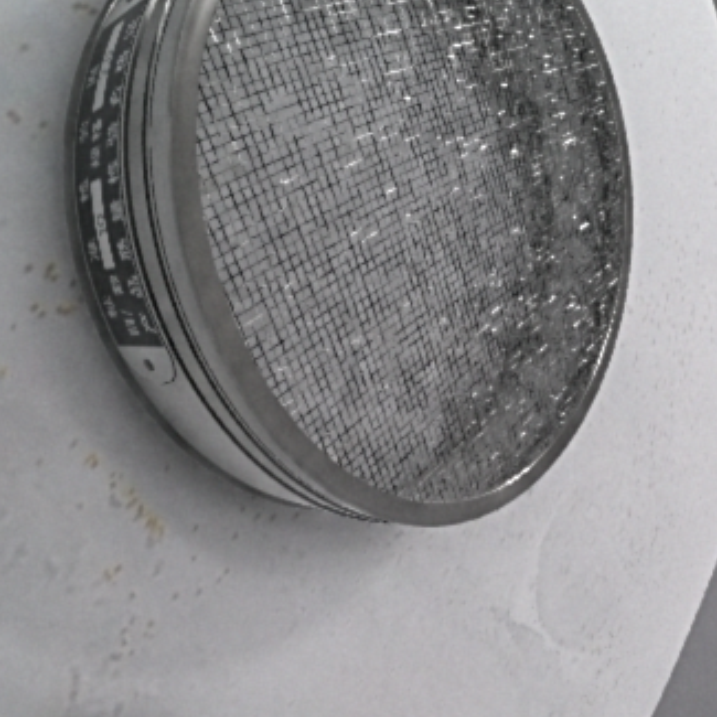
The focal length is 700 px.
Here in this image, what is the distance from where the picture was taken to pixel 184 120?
0.12 m

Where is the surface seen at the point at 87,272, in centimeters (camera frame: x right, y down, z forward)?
(-6.1, -2.2, 15.3)

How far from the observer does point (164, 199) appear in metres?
0.13

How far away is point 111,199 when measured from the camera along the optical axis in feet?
0.45

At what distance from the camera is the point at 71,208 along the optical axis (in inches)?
5.88

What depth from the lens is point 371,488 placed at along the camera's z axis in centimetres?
16.6

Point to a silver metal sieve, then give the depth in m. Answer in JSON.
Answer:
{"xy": [137, 76], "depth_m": 0.130}

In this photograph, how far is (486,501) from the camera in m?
0.20

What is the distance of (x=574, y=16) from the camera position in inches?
8.88

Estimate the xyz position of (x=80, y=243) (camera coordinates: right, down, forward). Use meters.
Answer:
(-0.062, -0.029, 0.151)

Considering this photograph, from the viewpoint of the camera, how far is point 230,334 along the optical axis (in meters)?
0.14
